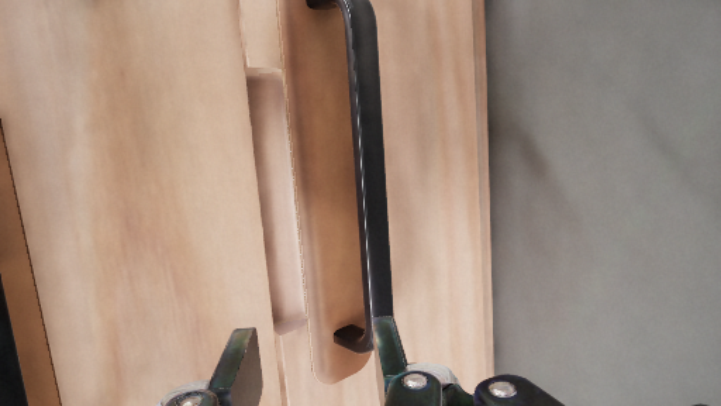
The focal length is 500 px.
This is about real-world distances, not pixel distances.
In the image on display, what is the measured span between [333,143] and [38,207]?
0.403ft

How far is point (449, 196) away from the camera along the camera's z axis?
11.76 inches

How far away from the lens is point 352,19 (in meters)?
0.199

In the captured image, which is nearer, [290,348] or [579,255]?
[290,348]

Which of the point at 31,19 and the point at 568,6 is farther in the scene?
the point at 568,6

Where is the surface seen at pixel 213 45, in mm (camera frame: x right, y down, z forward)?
(-60, -64, 202)

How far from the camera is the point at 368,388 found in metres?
0.271

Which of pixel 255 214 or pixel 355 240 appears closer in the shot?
pixel 255 214

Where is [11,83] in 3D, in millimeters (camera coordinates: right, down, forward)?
(-112, -38, 160)

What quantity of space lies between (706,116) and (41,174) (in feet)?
0.890

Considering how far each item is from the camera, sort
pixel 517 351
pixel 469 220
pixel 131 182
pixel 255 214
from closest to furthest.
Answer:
pixel 131 182 → pixel 255 214 → pixel 469 220 → pixel 517 351

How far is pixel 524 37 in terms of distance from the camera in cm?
29.1

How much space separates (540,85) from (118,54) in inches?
8.65

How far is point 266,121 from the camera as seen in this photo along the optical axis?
8.94 inches

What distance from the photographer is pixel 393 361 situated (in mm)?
128

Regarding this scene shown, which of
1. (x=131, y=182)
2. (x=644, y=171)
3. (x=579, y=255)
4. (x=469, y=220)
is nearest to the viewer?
(x=131, y=182)

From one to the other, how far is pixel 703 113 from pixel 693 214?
4.7 centimetres

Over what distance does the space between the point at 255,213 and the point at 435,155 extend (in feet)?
0.381

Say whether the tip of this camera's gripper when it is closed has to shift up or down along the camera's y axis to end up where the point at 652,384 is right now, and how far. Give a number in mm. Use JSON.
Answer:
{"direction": "down", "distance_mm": 48}

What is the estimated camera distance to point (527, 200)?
30.8 cm

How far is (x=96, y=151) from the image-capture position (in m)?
0.178

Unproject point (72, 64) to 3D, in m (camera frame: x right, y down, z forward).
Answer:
(-0.098, -0.047, 0.171)

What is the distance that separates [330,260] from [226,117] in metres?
0.084

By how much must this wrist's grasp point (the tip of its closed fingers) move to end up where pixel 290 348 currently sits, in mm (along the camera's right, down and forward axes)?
(-20, 21, 77)

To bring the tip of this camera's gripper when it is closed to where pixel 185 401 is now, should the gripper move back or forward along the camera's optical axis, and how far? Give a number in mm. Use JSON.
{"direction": "back", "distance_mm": 48}

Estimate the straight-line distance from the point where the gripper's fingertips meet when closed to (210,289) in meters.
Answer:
0.074

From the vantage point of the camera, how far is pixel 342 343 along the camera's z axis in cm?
24.4
